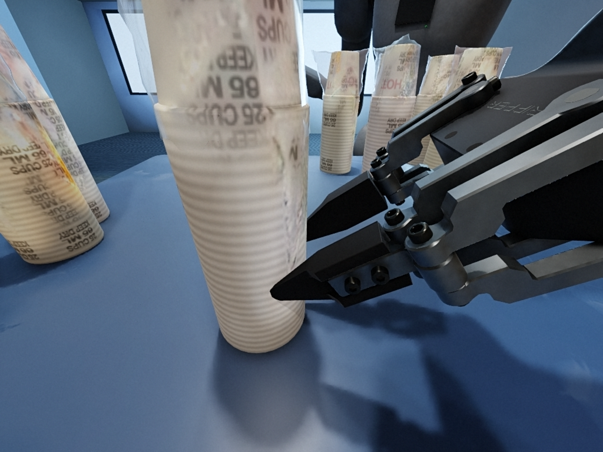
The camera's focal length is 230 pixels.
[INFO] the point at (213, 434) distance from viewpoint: 10.0 centimeters.
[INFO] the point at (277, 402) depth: 11.0 centimeters.
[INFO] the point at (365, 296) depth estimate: 8.0 centimeters.
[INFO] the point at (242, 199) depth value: 7.8 centimeters.
